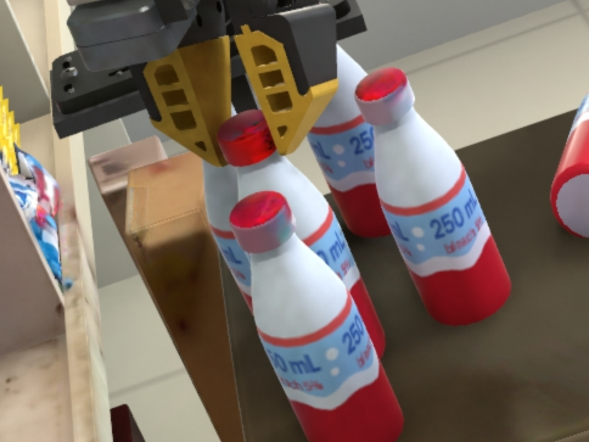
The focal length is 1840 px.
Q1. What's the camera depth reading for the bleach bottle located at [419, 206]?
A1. The depth is 85.0 cm.

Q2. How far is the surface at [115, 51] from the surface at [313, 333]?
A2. The distance is about 14.8 cm.

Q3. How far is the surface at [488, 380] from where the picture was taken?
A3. Roughly 84.6 cm.

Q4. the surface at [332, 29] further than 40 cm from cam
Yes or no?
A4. yes

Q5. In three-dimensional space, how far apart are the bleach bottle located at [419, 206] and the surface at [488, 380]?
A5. Estimated: 8.6 cm.

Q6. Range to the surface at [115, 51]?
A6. It's roughly 74.4 cm from the lens.

